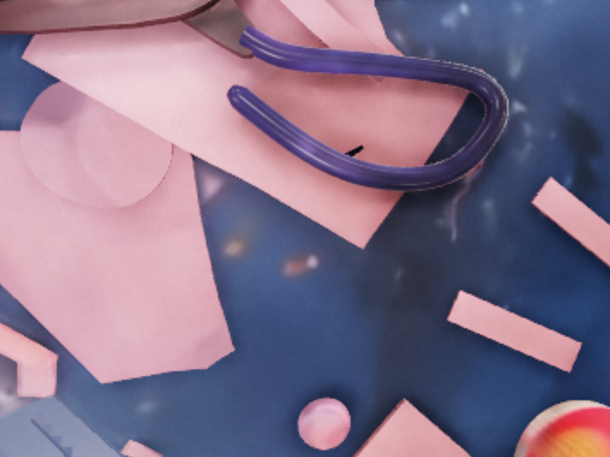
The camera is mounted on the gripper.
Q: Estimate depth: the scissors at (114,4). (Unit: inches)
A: 6.2 inches
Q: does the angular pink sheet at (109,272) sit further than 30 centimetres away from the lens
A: no
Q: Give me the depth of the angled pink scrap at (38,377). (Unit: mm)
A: 162 millimetres
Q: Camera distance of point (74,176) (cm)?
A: 16.5 centimetres
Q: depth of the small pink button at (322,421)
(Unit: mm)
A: 156 millimetres
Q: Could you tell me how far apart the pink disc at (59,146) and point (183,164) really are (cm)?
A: 4.3 centimetres
